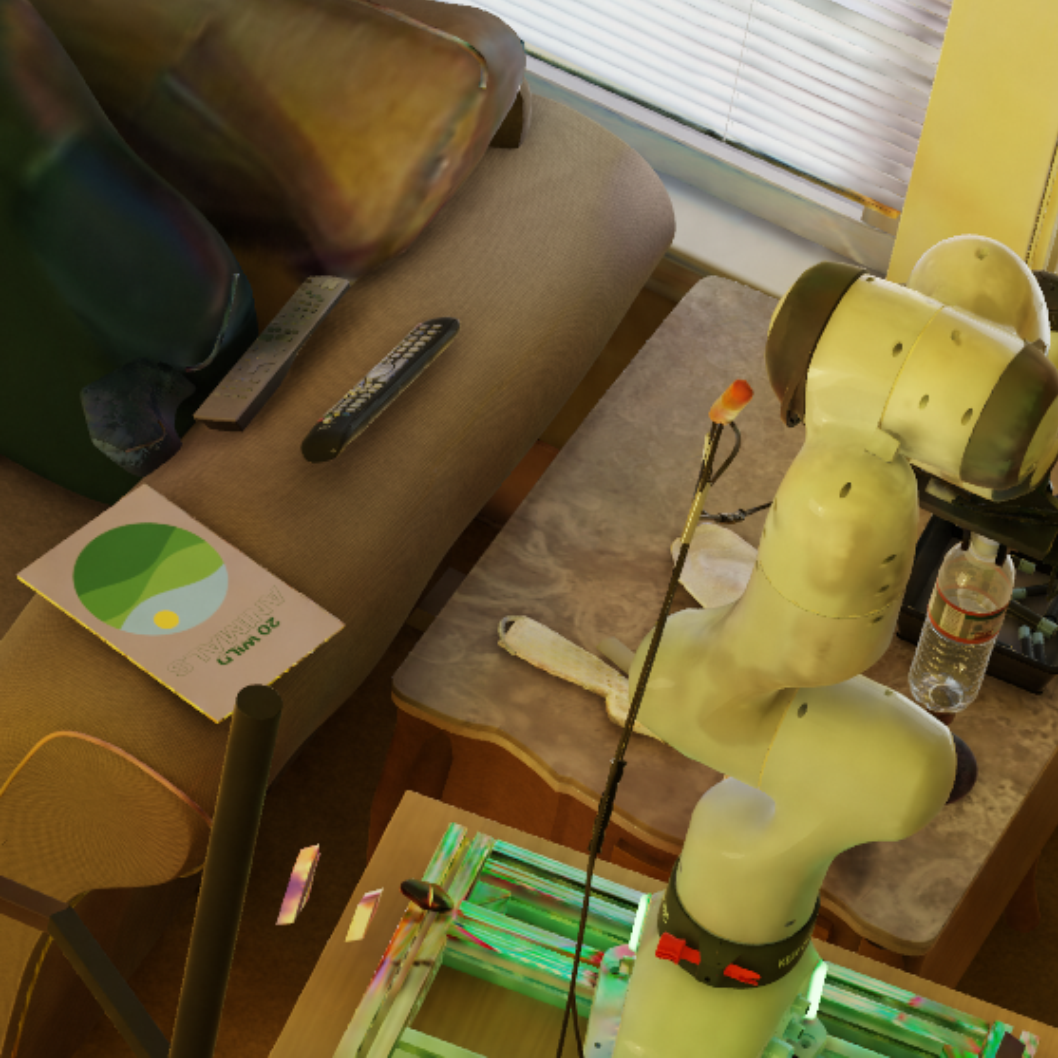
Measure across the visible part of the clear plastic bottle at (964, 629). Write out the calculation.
True span ~ 6.2 cm
Edges: (925, 618), (995, 639)
Span in the image = sqrt((995 - 925)**2 + (639 - 618)**2) = 73 px
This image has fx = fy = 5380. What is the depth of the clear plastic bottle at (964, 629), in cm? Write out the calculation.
Distance from the camera = focal length * true span / span in the image = 5380 * 6.2 / 73 = 456.9 cm
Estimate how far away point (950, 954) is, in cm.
475.2
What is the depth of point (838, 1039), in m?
4.239
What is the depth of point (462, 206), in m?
4.891
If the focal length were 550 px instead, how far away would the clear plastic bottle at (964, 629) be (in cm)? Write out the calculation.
Distance from the camera = focal length * true span / span in the image = 550 * 6.2 / 73 = 46.7 cm
